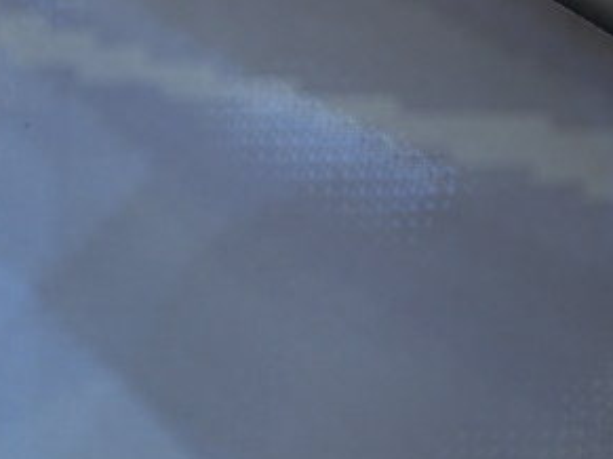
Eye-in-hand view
The scene depth at the surface at (x=95, y=350) is 25.9 centimeters.
From where the picture was taken, the surface at (x=576, y=394) is about 28.6 centimeters away.
The segment joining the surface at (x=95, y=350) and the surface at (x=405, y=354) has a length of 5.8 centimeters.
From where the picture was taken, the surface at (x=437, y=121) is about 31.3 centimeters away.
The surface at (x=405, y=354) has a depth from the camera of 27.9 centimeters.
The scene depth at the surface at (x=308, y=66) is 31.0 centimeters.
Seen from the camera, the surface at (x=285, y=346) lies at a depth of 27.2 centimeters.
